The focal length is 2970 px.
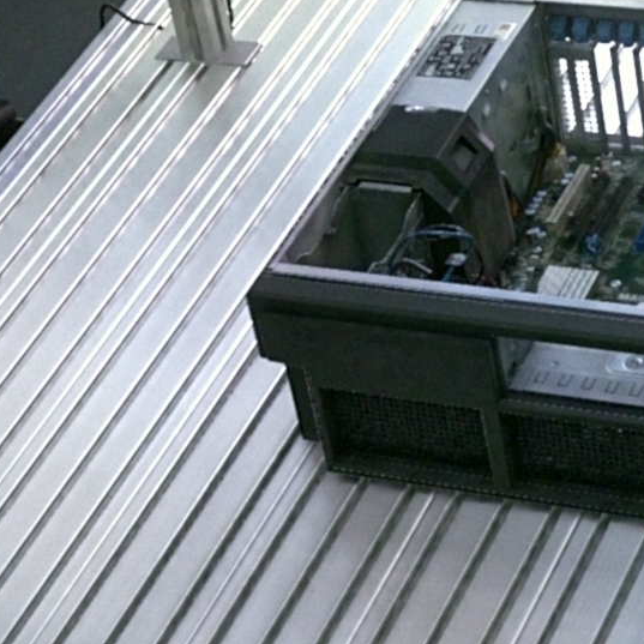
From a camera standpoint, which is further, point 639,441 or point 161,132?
point 161,132

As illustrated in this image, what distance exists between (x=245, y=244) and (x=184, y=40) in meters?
0.327

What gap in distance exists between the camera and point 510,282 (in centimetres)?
246.1

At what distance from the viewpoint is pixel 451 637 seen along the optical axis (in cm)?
217.1

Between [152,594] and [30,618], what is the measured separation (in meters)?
0.096

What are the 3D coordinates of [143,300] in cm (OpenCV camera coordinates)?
(-15.5, -1.9, 257.9)

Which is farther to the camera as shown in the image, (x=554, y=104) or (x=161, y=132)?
(x=161, y=132)

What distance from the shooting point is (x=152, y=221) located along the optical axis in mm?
2674

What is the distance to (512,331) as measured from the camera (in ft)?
7.102

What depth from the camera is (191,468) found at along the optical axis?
2.382m

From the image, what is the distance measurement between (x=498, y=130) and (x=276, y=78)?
1.378 feet

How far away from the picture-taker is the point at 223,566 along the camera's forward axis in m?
2.279

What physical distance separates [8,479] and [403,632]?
40.2 cm

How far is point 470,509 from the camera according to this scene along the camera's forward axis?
228.1 centimetres

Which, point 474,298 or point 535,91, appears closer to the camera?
point 474,298

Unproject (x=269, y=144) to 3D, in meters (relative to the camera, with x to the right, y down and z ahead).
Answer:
(-0.049, -0.165, 2.760)

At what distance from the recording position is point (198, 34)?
2.871m

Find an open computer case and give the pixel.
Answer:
[525, 405]
